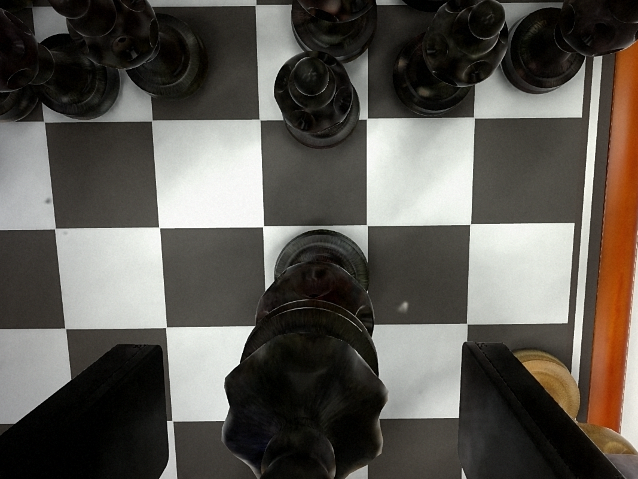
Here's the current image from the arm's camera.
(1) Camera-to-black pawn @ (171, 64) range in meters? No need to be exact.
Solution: The black pawn @ (171, 64) sits about 0.15 meters away.
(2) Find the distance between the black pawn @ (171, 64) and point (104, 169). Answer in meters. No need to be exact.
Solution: roughly 0.05 meters
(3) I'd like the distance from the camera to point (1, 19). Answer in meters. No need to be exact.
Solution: Its depth is about 0.12 meters.
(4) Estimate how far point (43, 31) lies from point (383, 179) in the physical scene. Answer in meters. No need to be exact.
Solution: ~0.13 meters
